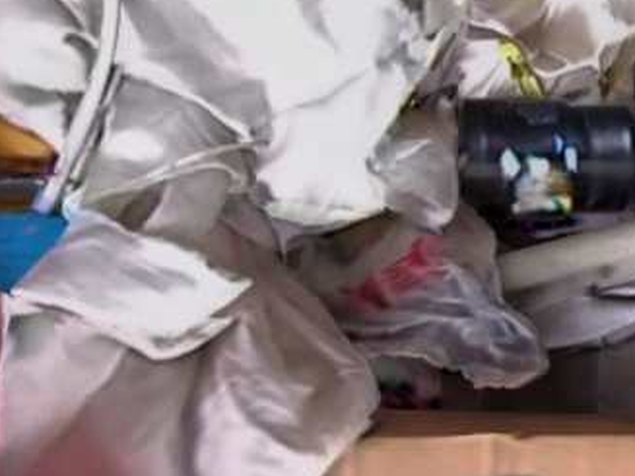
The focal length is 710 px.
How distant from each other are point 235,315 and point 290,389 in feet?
0.20

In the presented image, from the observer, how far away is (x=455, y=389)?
317 millimetres

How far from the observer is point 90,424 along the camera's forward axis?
0.24 m

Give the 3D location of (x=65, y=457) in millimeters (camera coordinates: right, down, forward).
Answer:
(-84, 73, 236)

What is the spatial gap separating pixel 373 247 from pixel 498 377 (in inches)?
3.87

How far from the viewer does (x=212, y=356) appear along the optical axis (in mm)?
268

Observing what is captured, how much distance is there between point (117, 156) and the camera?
0.31 meters

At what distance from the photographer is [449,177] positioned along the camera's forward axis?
0.34 m

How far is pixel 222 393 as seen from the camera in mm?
247

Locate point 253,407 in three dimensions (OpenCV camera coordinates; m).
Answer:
(-0.021, 0.057, 0.236)

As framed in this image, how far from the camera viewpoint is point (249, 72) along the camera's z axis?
0.35 m

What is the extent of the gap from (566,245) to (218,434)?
0.684 ft

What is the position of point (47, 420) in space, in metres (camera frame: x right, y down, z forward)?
(-0.091, 0.062, 0.240)

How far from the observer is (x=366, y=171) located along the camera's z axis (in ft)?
1.15

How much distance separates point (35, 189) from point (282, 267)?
12.1 cm

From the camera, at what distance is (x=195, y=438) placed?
23.8cm

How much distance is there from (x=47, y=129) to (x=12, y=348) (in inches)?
4.07
